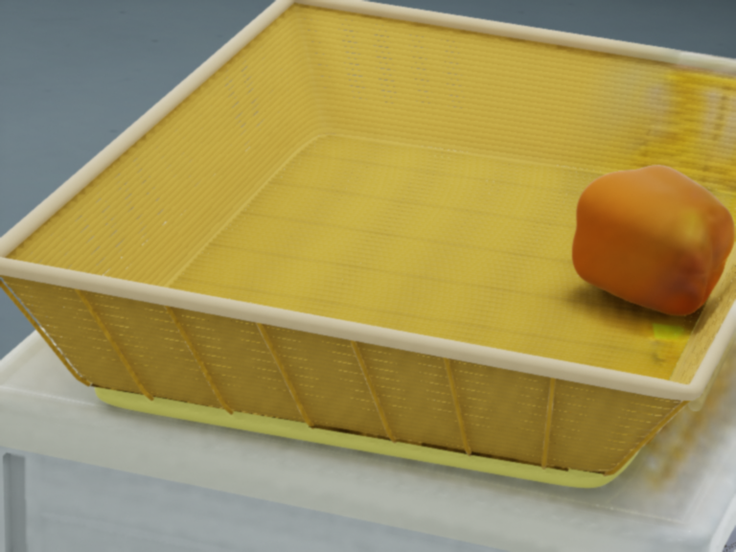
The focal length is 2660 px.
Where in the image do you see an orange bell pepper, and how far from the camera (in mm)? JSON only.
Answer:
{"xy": [637, 223], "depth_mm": 1254}

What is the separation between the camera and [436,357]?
1112 millimetres

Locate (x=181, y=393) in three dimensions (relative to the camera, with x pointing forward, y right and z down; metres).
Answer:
(1.179, -0.083, 0.052)

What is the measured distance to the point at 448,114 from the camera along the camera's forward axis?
1.484m

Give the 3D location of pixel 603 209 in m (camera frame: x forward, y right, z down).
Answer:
(1.268, 0.112, -0.032)

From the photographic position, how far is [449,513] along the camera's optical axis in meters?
1.143

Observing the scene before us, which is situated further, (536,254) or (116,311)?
(536,254)

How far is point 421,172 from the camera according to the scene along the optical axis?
1.445 meters

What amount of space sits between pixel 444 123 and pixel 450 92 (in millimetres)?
18

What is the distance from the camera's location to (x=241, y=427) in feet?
3.873

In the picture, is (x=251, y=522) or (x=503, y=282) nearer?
(x=251, y=522)

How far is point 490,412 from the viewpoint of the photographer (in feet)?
3.690

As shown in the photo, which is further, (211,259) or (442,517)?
(211,259)

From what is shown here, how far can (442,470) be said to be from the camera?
115.6 cm

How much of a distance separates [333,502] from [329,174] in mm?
316

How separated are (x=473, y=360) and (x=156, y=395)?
164mm

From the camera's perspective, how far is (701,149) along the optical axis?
1443 millimetres

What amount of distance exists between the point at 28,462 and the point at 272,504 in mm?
120
